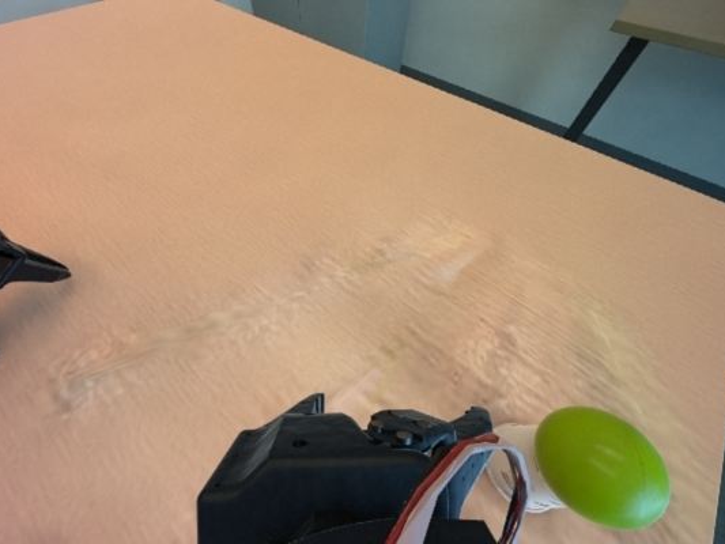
Measure the point at (229, 36) to the point at (444, 185), straight line. Report lengths in inches.
Answer:
26.7in
The green ball seen at (593, 459) or the point at (412, 342): which one is nearer the camera?
Answer:
The green ball seen at (593, 459)
What's the distance from my viewpoint to the point at (444, 185) in inches?
Answer:
17.9in
Depth to the point at (601, 238), please. Report lengths in inches.
Answer:
16.4in
Can you tell if the point at (569, 418) is more than 14in away from the camera? True or false?
Answer:
False
Find the distance between the point at (229, 36) and the camera. Report lengths in inches.
Answer:
27.8in
